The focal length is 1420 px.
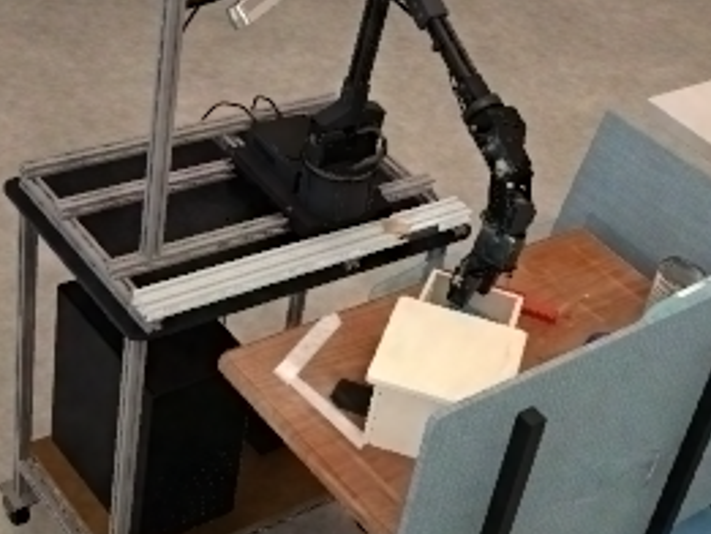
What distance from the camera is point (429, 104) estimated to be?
3510 millimetres

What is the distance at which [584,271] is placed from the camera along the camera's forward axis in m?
1.88

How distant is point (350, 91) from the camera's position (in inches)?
69.06

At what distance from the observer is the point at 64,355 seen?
2.05 m

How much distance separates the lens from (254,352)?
164.8cm

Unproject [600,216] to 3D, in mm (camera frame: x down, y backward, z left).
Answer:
(-71, -1980, -345)

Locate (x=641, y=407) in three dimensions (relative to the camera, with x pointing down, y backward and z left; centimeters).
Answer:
(14.4, -143.3, -29.3)

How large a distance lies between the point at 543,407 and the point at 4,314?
5.173 ft

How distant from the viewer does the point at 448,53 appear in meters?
1.58

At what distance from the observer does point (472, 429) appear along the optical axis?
1239 mm

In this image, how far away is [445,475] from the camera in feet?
4.12

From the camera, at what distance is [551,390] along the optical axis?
1289 mm

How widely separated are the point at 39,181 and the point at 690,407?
881 mm

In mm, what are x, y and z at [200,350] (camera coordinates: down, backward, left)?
(112, -1936, 207)

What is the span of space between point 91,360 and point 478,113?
713 millimetres

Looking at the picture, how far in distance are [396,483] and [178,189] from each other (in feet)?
1.88

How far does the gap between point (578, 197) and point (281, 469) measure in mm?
630

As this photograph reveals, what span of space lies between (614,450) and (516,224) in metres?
0.27
